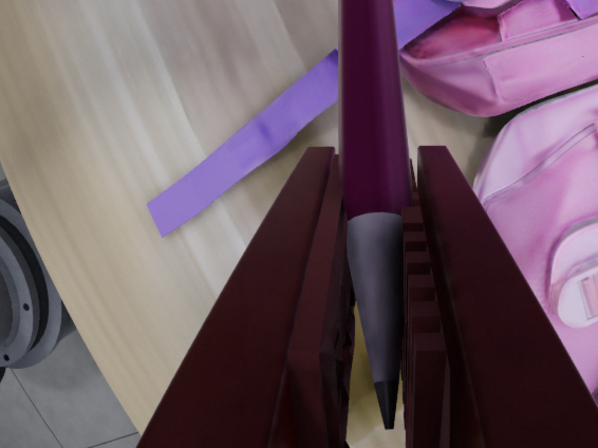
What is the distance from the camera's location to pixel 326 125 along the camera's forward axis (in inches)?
13.14

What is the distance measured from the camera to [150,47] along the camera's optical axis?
34.1 cm

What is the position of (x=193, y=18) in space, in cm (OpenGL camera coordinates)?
(-7.0, 12.9, -33.2)

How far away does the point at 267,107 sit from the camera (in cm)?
33.0

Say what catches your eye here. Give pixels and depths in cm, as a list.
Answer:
- purple backpack strap (313, 103): 30.5 cm
- dark magenta pencil (373, 112): 6.1 cm

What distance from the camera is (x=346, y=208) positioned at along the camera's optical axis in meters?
0.057

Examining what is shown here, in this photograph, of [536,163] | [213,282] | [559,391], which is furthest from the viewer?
[213,282]

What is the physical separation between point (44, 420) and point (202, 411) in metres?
1.618

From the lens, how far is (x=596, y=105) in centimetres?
26.5

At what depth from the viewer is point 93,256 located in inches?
15.07

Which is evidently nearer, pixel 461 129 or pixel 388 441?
pixel 461 129

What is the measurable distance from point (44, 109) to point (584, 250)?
0.367m

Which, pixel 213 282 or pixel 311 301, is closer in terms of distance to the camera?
pixel 311 301

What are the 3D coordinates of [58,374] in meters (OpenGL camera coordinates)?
(-0.636, -0.396, -1.326)

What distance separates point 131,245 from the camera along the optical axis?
14.77 inches

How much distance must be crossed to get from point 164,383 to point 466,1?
330 millimetres

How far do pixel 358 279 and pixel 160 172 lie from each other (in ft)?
1.060

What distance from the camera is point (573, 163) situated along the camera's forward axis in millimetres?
277
